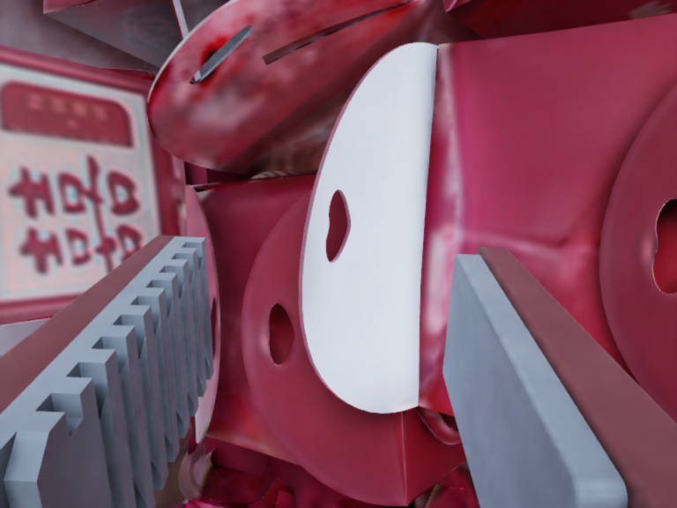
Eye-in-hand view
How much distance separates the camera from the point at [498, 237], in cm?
12.1 cm
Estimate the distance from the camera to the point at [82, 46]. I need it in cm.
29.7 cm
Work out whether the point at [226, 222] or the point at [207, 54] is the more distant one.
the point at [226, 222]
